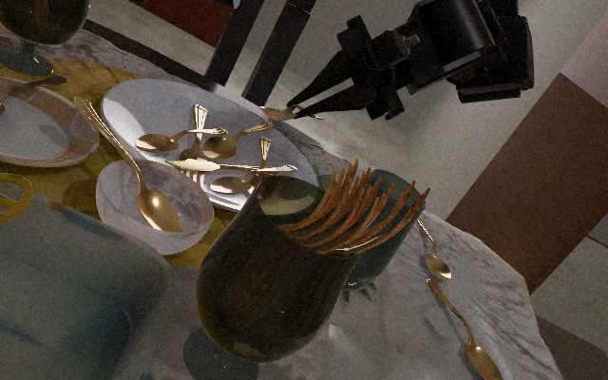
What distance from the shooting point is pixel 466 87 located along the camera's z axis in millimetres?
718

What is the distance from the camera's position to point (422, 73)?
0.514 meters

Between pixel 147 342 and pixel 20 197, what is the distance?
0.131 m

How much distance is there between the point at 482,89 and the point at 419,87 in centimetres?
26.9

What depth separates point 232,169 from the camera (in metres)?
0.599

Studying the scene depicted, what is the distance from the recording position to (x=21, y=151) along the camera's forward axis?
46.4cm

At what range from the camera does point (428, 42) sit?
505 millimetres

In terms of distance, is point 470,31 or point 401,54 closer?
point 401,54

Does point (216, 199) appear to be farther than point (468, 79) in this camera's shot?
No

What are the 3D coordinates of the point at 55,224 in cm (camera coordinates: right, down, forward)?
(-15.9, 2.2, 34.4)

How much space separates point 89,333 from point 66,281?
1.77 inches

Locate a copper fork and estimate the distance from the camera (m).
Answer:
[368, 242], 0.323 m

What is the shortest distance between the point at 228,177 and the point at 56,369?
0.311 metres

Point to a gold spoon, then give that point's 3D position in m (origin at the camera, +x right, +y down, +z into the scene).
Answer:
(275, 113), at (-0.027, -0.070, 0.493)

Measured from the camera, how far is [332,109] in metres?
0.562

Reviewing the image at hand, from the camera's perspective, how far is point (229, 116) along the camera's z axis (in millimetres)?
719

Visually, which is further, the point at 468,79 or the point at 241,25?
the point at 241,25

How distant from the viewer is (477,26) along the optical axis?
51.2 centimetres

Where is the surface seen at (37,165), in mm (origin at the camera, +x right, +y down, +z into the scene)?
(-218, -20, 440)
